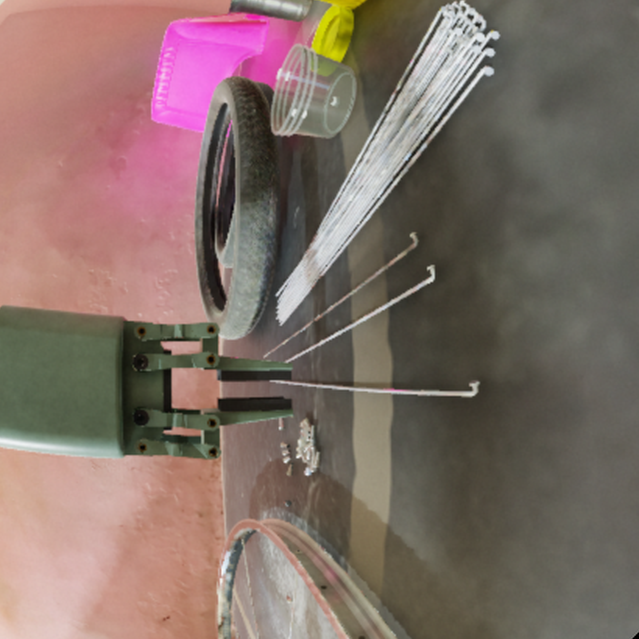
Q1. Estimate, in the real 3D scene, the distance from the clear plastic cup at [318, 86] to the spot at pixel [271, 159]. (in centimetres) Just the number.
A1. 14.3

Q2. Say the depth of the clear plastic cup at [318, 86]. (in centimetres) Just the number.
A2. 19.2

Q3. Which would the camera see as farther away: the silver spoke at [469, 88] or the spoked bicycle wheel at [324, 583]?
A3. spoked bicycle wheel

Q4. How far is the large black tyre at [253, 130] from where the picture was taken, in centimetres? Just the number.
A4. 31.5

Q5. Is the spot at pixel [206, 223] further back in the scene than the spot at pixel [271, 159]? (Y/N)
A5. Y.

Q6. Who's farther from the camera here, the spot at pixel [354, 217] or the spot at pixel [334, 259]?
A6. spot at pixel [334, 259]

